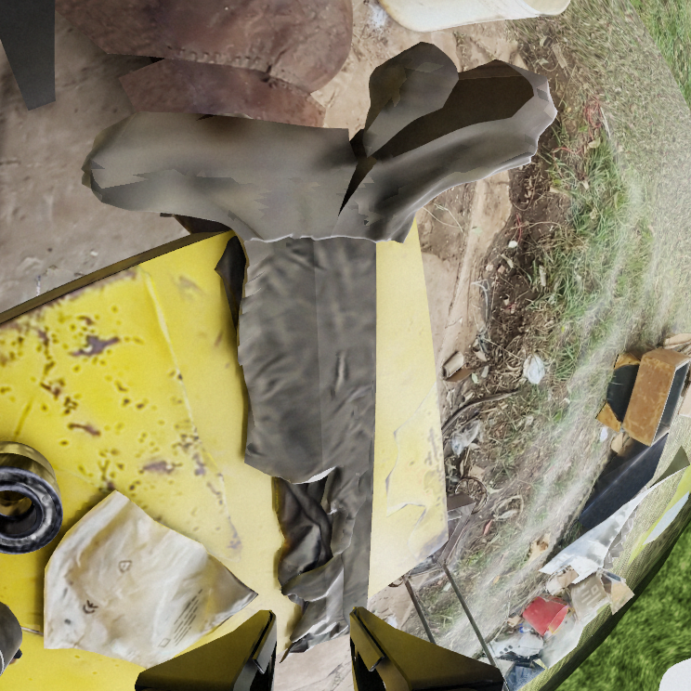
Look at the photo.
> To aim at the dark grey cloth rag seen at x=295, y=317, where should the TCP go, across and up or down? Give it in inches. Answer in JSON. Positive means right and down.
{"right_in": -0.3, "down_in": -4.5}
> How far am I from the ball bearing seen at x=20, y=467, measured at the fingertips? Give it in inches. Answer in JSON.
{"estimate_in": 5.7}
> How far off are the gripper fingertips from the plastic bag seen at x=92, y=583? Give it in inches. Answer in JSON.
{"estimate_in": 6.5}
